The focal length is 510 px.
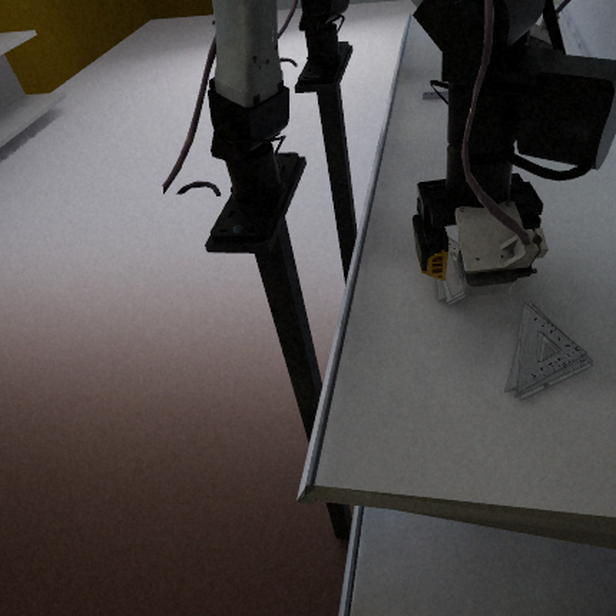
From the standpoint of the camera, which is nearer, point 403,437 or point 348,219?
point 403,437

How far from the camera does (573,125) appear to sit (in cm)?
34.3

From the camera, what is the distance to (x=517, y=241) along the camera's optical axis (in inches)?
15.54

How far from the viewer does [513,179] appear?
18.57 inches

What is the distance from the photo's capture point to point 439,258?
490mm

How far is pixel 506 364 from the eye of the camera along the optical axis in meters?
0.453

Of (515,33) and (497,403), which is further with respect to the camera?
(497,403)

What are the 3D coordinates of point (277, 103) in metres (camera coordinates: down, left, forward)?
(-0.228, 0.032, 0.567)

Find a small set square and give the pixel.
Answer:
(526, 380)

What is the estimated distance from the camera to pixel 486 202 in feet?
1.122

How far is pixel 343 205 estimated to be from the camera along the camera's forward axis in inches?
47.50

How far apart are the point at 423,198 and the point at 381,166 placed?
27.2 centimetres

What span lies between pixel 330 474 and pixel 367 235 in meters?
0.309

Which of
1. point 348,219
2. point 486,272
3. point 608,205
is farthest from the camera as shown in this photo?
point 348,219

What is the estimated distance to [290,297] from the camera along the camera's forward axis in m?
0.779

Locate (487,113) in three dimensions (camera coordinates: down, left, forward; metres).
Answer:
(-0.149, -0.139, 0.379)

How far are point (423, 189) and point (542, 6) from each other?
17.7 centimetres

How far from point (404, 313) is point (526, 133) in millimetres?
212
